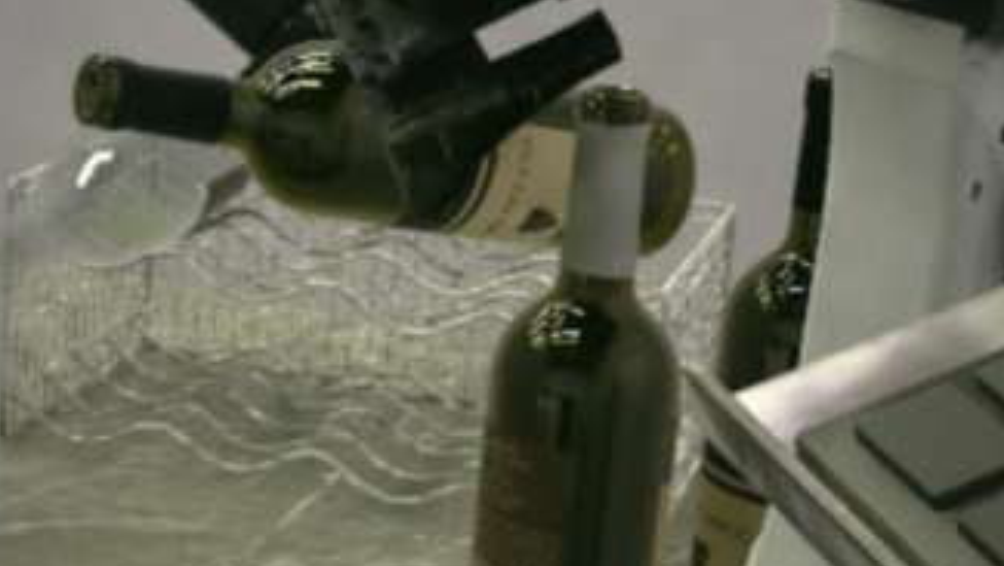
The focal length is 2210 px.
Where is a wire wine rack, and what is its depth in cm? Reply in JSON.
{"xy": [273, 450], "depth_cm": 124.0}
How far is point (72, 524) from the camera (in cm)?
112.9
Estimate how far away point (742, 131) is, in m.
1.434
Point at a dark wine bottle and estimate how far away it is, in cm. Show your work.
Pixel: (591, 338)
Endpoints: (504, 330), (676, 348)
Span in pixels = sqrt((676 - 504)^2 + (348 - 330)^2) = 173 px
Real span ≈ 6.6 cm
Depth = focal length * real span / span in pixels = 2210 * 6.6 / 173 = 84.3 cm
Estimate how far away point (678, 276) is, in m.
1.129
